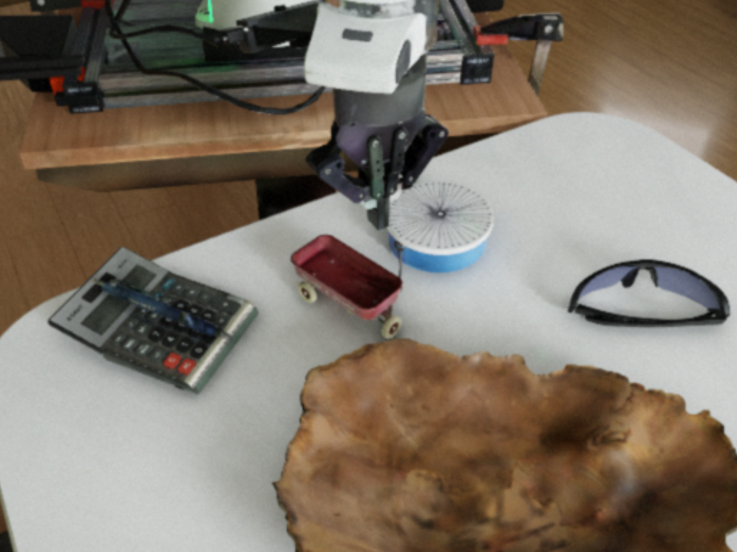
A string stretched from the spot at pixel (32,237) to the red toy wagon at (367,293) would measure 143 cm.
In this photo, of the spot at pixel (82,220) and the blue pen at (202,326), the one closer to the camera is the blue pen at (202,326).
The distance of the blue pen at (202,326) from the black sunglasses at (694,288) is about 43 cm.
